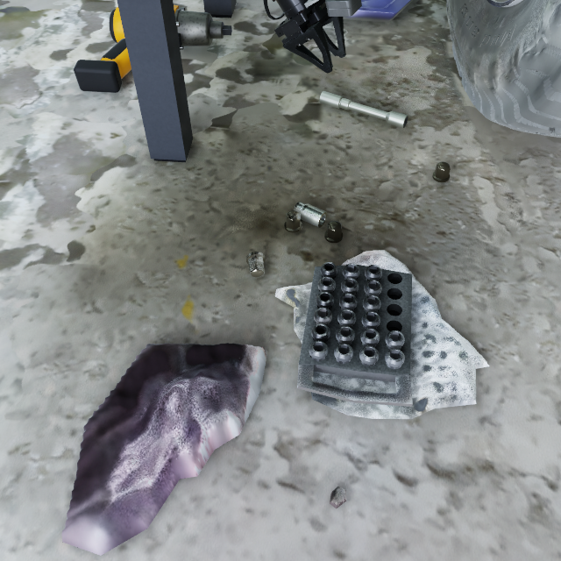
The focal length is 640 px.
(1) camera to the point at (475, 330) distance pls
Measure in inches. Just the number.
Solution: 30.5
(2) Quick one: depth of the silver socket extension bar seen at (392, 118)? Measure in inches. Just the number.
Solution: 40.5
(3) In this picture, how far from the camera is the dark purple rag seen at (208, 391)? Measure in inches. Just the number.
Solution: 26.5
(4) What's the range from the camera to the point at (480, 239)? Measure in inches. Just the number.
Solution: 34.3
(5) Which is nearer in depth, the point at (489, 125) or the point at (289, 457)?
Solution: point at (289, 457)
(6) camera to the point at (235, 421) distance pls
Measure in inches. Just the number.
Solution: 26.5
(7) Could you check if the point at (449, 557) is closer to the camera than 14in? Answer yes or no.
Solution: no
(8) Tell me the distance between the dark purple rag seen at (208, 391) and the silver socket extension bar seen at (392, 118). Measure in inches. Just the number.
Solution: 22.8
